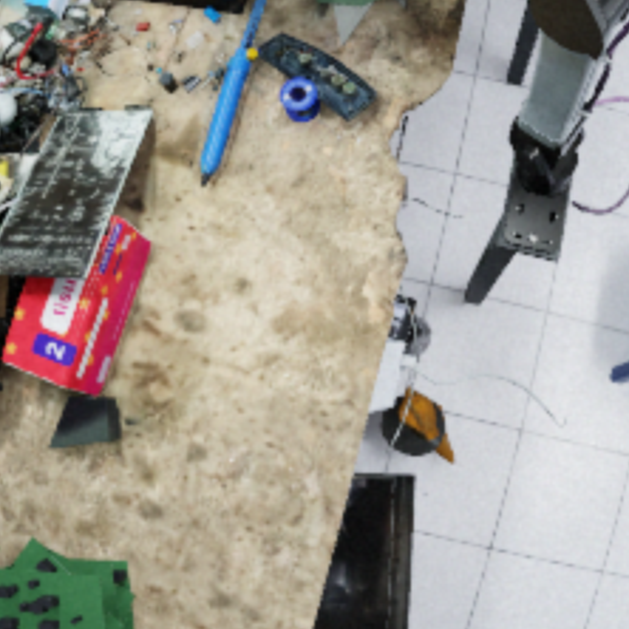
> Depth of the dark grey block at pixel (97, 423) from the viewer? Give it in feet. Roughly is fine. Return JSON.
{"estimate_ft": 3}
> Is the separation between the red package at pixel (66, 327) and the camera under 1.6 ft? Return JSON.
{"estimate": false}
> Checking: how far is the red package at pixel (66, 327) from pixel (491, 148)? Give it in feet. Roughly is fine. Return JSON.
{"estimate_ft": 4}
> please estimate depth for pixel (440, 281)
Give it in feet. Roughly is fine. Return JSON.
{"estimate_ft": 5}
